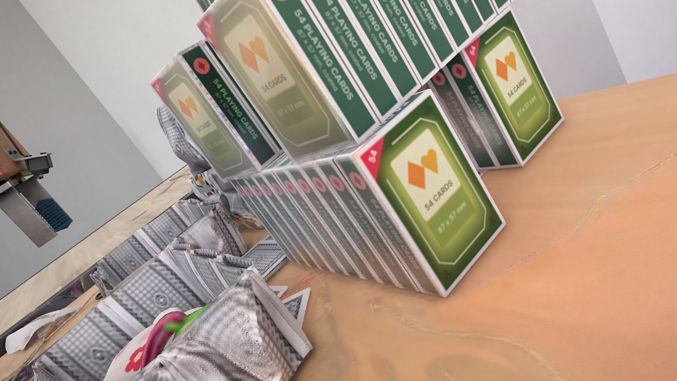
Estimate how far from the lens pixel (667, 165) is. Answer: Maybe 23 cm.
Looking at this photo, is the white cloth at (14, 342) farther from the camera than pixel (281, 168)? True or false? Answer: True.
Pixel (470, 290) and pixel (506, 7): which of them is farther from the lens? Answer: Pixel (506, 7), it's more distant.
distance from camera to pixel (8, 153)? Answer: 56 cm or so.
How far off is pixel (299, 172) from whoever took this picture? Answer: 27 cm, roughly.
camera to pixel (8, 357) distance pls Answer: It's about 74 cm away.
